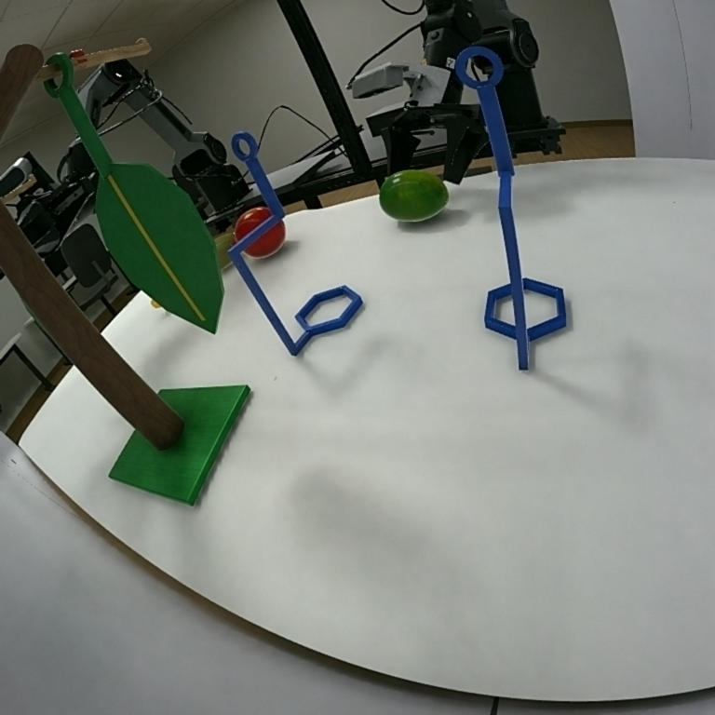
Quick one: depth of the surface at (599, 545), in cm? Just the number.
Answer:
12.0
I want to know how far the leaf at (177, 268) is from the camera. I need it in cm. Just the number.
Answer:
17.4
please estimate depth for the blue hanging holder at (266, 308)
I need it in cm. Just the number.
Answer:
27.1
